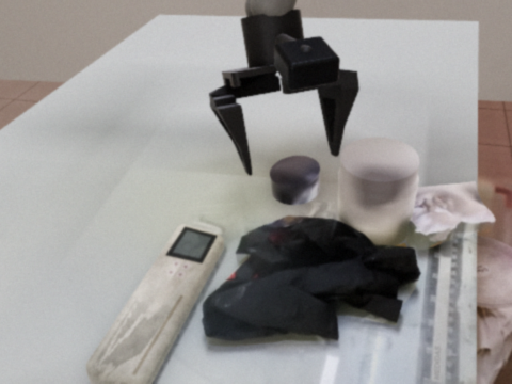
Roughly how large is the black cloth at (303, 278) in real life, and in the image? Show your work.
Real size ≈ 16.5 cm
Endpoints: (221, 282), (420, 274)
Size in the image = √((420 − 221)² + (282 − 274)²) = 199 px
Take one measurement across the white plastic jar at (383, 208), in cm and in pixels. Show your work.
Real size ≈ 6.6 cm
Endpoints: (338, 205), (412, 211)
Size in the image = √((412 − 338)² + (211 − 205)²) = 74 px
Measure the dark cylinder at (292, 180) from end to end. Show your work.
Real size ≈ 5.2 cm
Endpoints: (269, 180), (320, 180)
Size in the image = 320 − 269 = 51 px
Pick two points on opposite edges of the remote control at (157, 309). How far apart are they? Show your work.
Real size ≈ 4.8 cm
Endpoints: (133, 294), (182, 326)
Size in the image = √((182 − 133)² + (326 − 294)²) = 59 px
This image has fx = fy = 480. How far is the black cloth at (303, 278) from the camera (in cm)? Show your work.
Depth = focal length × real size ÷ size in the image = 480 × 16.5 ÷ 199 = 39.8 cm
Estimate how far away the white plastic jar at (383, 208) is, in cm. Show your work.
Depth = focal length × real size ÷ size in the image = 480 × 6.6 ÷ 74 = 42.8 cm
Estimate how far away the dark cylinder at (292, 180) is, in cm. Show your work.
Depth = focal length × real size ÷ size in the image = 480 × 5.2 ÷ 51 = 48.9 cm
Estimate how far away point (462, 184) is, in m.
0.499
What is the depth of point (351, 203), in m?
0.424
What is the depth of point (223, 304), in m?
0.386
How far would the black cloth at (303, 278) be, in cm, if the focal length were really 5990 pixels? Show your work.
Depth = focal length × real size ÷ size in the image = 5990 × 16.5 ÷ 199 = 496.7 cm
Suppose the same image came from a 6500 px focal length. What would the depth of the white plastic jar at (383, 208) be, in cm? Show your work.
Depth = focal length × real size ÷ size in the image = 6500 × 6.6 ÷ 74 = 579.7 cm
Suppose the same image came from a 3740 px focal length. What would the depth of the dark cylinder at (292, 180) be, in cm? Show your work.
Depth = focal length × real size ÷ size in the image = 3740 × 5.2 ÷ 51 = 381.3 cm
